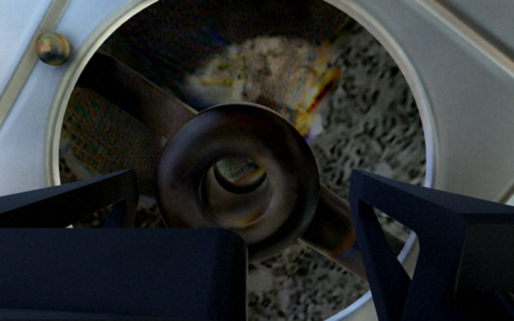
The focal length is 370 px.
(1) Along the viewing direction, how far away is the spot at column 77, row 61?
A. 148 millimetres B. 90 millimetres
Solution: A
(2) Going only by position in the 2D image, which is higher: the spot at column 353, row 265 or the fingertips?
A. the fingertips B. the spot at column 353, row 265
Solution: A
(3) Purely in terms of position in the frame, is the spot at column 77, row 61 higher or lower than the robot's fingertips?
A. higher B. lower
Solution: A
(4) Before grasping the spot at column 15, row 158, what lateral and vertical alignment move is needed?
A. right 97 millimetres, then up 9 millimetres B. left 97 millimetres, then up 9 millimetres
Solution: B
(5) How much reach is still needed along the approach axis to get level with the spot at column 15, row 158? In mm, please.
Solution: 6 millimetres
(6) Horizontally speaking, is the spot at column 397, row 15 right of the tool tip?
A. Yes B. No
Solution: A
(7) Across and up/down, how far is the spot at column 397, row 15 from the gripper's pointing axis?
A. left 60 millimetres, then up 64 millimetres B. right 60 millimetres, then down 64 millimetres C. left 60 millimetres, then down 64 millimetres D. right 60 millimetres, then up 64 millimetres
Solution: D
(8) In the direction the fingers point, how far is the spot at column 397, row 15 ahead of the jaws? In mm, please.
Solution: 20 millimetres
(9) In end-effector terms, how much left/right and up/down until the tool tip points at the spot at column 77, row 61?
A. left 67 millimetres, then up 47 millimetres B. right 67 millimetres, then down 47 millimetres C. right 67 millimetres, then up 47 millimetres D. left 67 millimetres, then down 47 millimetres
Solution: A
